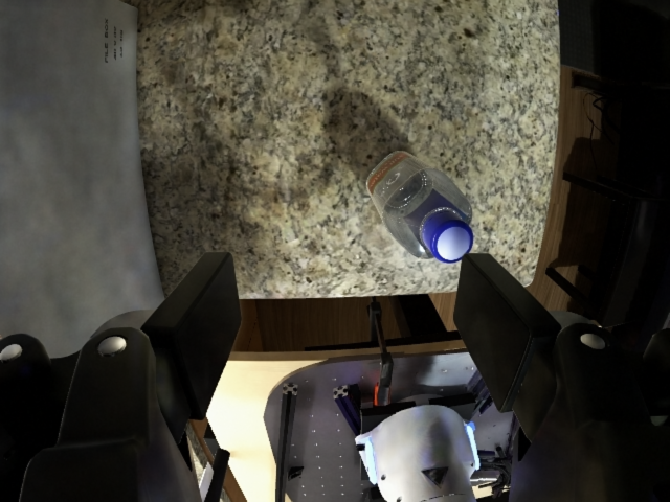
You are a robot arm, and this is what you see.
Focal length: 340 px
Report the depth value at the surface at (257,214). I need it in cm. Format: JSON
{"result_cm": 38.1}
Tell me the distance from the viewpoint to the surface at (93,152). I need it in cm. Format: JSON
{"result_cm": 24.2}
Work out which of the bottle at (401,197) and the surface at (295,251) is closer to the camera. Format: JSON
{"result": "bottle at (401,197)"}
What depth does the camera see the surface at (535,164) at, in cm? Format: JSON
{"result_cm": 36.1}
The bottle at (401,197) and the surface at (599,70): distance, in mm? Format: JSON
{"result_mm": 1639}
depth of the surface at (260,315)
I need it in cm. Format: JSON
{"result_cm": 152.6}
